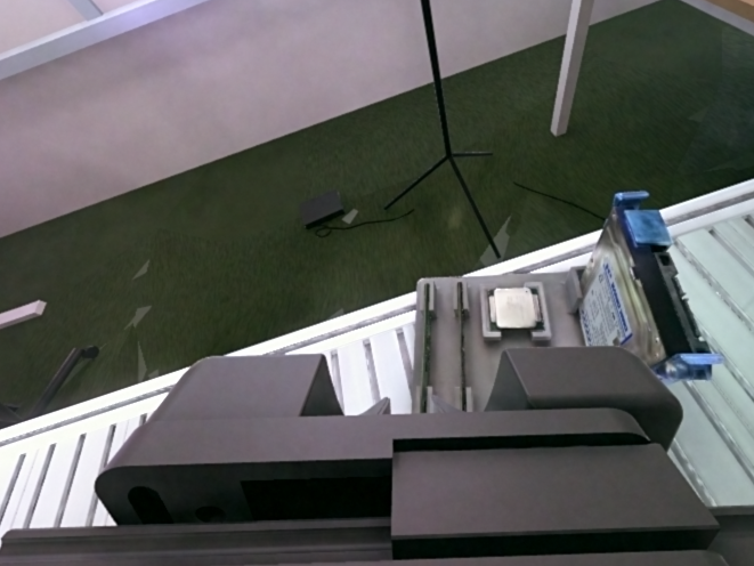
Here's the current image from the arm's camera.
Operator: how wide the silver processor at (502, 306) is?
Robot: 52 mm
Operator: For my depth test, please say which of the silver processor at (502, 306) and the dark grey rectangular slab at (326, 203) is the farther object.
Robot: the dark grey rectangular slab
